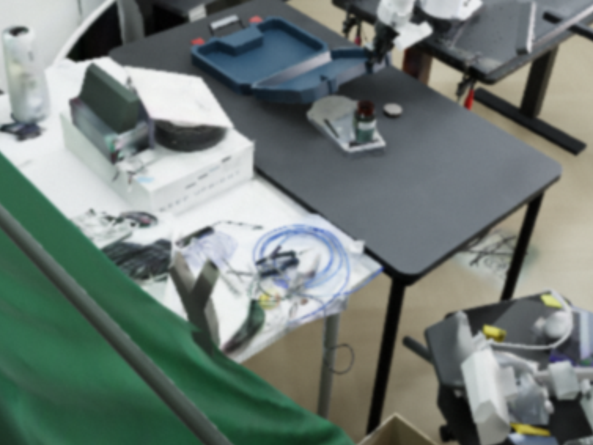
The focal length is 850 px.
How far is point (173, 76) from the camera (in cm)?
229.8
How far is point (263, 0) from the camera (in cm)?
300.1
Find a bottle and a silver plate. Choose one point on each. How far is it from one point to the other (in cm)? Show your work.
Bottle: pixel (367, 129), depth ≈ 234.3 cm
Silver plate: pixel (326, 109), depth ≈ 248.9 cm
Difference in the image plane ≈ 14.3 cm
Depth difference = 248.9 - 234.3 = 14.6 cm
Distance = √(difference in the image plane² + depth difference²) = √(14.3² + 14.6²) = 20.4 cm
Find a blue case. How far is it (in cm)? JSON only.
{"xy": [263, 55], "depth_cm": 270.3}
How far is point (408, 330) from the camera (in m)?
2.89
